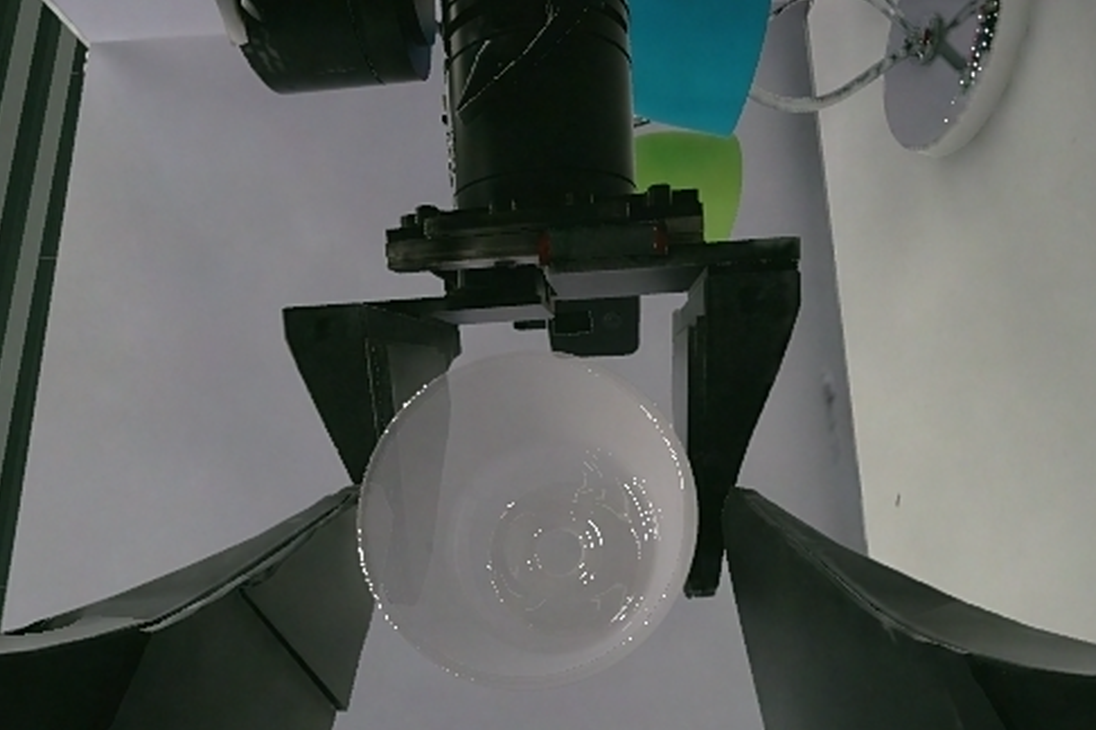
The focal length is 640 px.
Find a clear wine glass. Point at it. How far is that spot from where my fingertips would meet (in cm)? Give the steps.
Where the fingertips would meet: at (551, 481), depth: about 14.2 cm
Clear wine glass: at (560, 485), depth: about 20.1 cm
Forward = object depth - fingertip depth = 20.1 - 14.2 = 5.9 cm
Right of the fingertips: about 0.4 cm
Down from the fingertips: about 0.6 cm
Straight-line distance = sqrt(forward^2 + right^2 + down^2) = sqrt(5.9^2 + 0.4^2 + 0.6^2) = 5.9 cm
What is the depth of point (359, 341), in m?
0.161
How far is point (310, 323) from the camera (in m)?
0.162
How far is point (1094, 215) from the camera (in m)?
0.344
